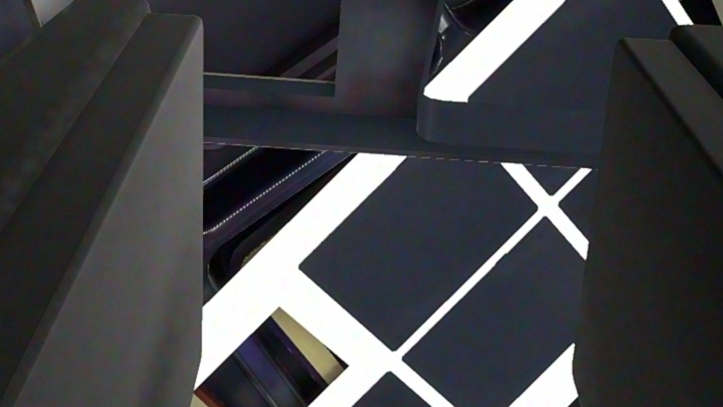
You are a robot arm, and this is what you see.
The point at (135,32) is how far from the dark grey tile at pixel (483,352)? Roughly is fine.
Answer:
Approx. 19 cm.
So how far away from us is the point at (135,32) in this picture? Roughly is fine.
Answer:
Approx. 6 cm.
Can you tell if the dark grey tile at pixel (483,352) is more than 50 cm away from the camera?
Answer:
No.
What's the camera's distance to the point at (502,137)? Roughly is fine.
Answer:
Approx. 13 cm.
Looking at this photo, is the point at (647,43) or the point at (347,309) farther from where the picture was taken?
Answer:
The point at (347,309).
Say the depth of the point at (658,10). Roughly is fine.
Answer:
Approx. 23 cm.
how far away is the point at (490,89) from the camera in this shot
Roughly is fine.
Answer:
Approx. 22 cm.
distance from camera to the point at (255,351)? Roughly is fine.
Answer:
Approx. 24 cm.
